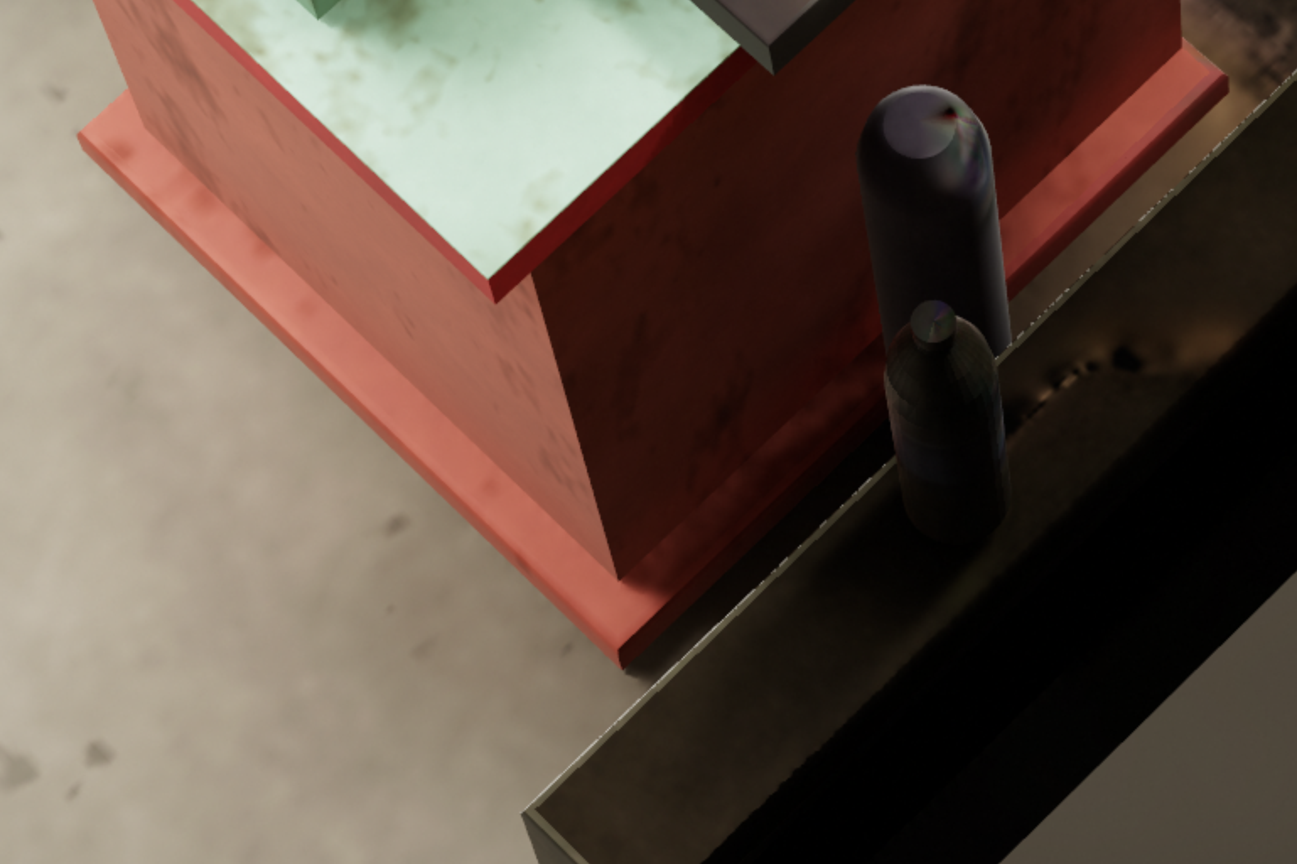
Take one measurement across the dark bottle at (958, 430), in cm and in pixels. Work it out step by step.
Real size ≈ 7.7 cm
Edges: (894, 439), (1003, 424)
Size in pixels = sqrt((1003 - 894)^2 + (439 - 424)^2) = 110 px
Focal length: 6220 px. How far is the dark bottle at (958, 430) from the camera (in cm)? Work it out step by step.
Distance = focal length * real size / size in pixels = 6220 * 7.7 / 110 = 435.4 cm
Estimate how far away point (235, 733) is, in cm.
470.3
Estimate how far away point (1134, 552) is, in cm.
458.4
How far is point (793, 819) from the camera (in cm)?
440.6
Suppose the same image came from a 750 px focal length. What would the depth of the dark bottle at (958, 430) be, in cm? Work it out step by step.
Distance = focal length * real size / size in pixels = 750 * 7.7 / 110 = 52.5 cm
